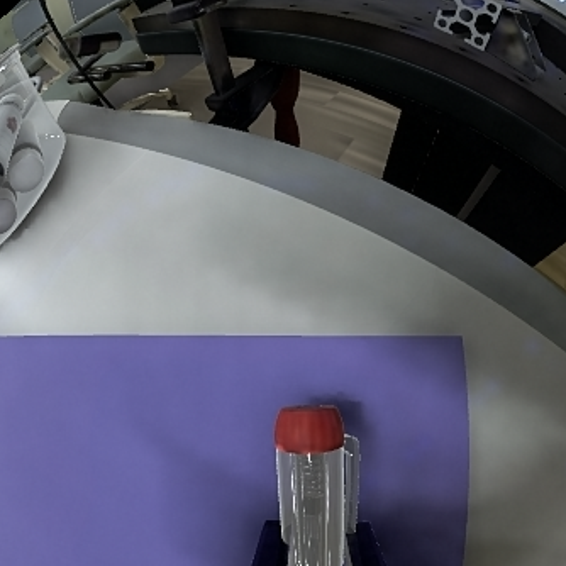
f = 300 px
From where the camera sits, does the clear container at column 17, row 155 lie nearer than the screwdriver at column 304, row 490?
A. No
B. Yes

A

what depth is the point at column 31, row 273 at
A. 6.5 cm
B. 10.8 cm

B

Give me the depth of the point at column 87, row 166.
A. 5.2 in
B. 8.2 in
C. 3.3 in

A

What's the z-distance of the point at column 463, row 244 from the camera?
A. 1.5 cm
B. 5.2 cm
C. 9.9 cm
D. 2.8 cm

C

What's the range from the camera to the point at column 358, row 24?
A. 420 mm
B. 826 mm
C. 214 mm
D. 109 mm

D

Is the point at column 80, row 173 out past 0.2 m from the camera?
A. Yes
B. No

B

